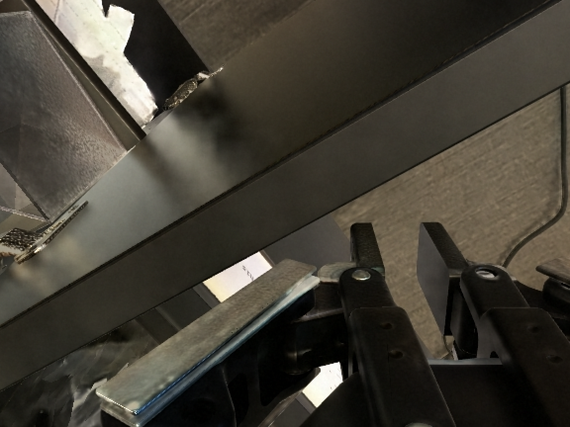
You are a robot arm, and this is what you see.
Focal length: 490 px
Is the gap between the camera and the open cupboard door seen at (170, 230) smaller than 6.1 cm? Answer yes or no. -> No
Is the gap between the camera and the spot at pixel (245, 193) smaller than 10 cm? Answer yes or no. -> No
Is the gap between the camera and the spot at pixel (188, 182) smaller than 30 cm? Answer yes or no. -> Yes
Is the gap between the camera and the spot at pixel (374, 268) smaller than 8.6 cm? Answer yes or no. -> No
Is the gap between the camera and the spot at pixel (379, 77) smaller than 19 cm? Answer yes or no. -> Yes
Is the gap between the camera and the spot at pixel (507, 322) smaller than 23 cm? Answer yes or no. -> Yes
